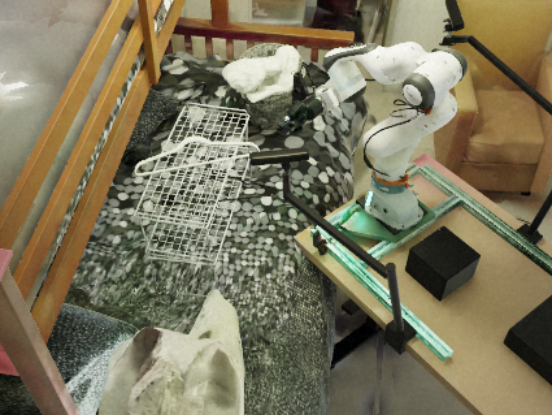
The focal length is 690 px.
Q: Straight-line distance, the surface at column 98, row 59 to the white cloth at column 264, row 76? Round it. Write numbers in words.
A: One hundred nine centimetres.
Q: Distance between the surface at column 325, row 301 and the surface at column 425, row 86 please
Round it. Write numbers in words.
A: Ninety-five centimetres.
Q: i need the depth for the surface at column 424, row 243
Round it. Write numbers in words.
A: Two hundred thirty-eight centimetres.
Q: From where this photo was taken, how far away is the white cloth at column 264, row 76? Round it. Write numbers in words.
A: Two hundred sixty-six centimetres.
